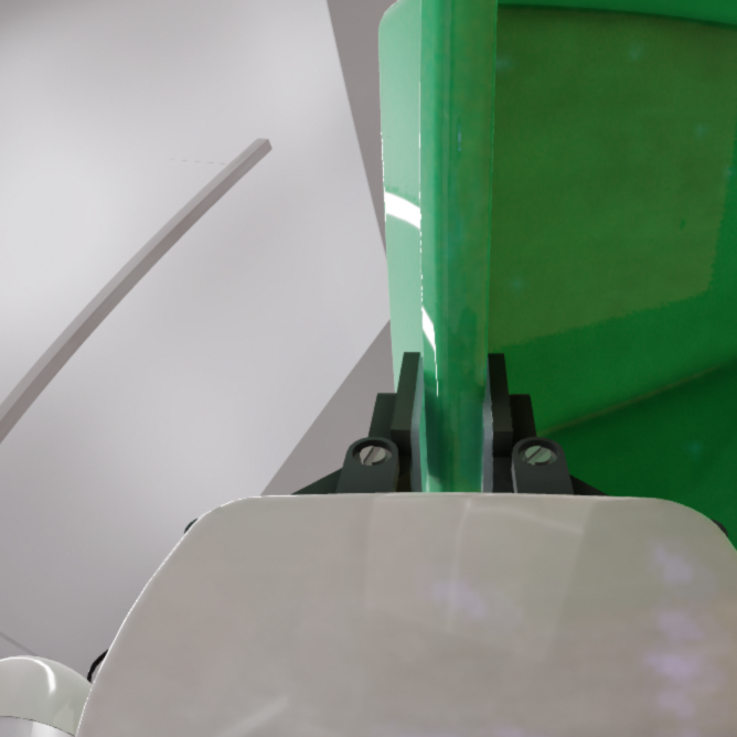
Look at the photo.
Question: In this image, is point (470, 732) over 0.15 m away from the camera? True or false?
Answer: False.

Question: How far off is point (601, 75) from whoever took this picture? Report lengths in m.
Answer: 0.250 m.

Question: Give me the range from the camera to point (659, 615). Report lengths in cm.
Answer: 7.8 cm.

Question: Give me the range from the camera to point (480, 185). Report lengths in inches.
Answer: 4.9 in.

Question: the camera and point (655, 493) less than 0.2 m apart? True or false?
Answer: False.

